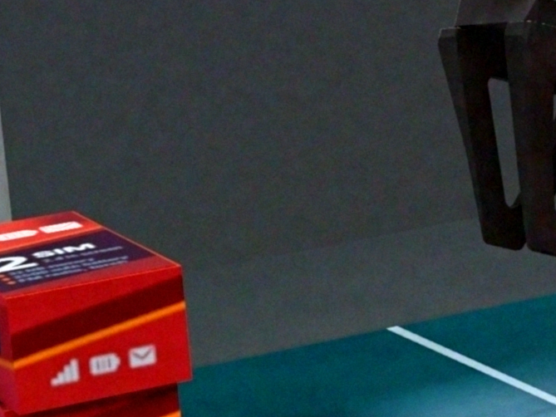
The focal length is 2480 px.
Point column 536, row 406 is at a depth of 136.4 cm.
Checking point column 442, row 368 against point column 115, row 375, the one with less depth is point column 115, row 375.
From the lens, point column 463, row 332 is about 152.2 cm away.
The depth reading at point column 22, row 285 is 107.6 cm.
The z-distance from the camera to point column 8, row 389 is 107.7 cm.
